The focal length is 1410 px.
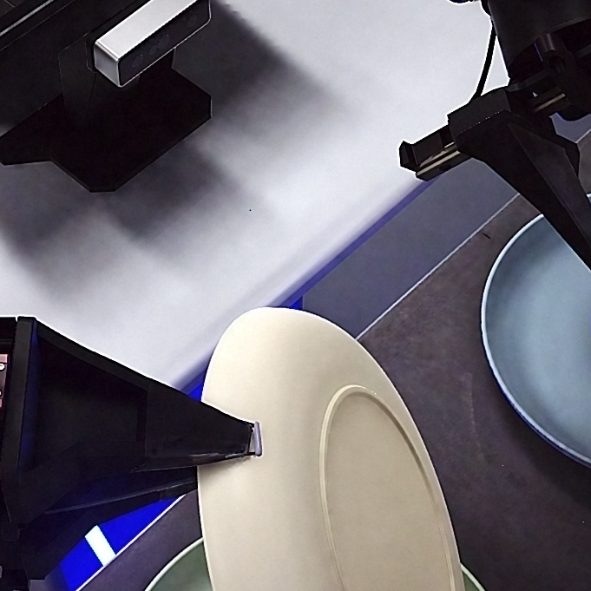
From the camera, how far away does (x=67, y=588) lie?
1214 mm

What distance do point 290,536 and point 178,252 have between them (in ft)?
1.319

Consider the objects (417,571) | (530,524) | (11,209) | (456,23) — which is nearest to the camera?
(417,571)

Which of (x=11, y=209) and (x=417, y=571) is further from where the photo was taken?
(x=11, y=209)

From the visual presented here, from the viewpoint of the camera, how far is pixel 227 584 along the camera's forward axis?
1.461 ft

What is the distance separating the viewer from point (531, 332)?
2.606 ft

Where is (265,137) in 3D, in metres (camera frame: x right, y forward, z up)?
(-0.019, 0.887, 0.099)

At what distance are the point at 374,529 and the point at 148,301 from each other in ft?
1.102

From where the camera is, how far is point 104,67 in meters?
0.779

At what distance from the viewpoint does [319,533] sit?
0.468m

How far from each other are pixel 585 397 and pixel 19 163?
0.373 metres

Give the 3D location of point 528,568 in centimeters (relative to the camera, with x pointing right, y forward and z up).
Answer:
(11.9, 71.5, -13.9)

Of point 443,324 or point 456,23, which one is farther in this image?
point 456,23

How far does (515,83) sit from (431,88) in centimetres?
34.7

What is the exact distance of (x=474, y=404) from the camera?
30.38 inches

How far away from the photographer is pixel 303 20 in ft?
3.102

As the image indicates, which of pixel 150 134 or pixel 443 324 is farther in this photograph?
pixel 150 134

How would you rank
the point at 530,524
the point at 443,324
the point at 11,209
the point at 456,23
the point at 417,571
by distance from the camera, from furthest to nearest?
the point at 456,23, the point at 11,209, the point at 443,324, the point at 530,524, the point at 417,571

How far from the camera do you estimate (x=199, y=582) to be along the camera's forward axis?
0.702m

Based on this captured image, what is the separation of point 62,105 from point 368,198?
0.206 m

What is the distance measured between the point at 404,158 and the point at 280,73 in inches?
12.98

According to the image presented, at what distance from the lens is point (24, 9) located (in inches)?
29.41

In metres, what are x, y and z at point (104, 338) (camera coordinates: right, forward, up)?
(-0.109, 0.802, -0.025)
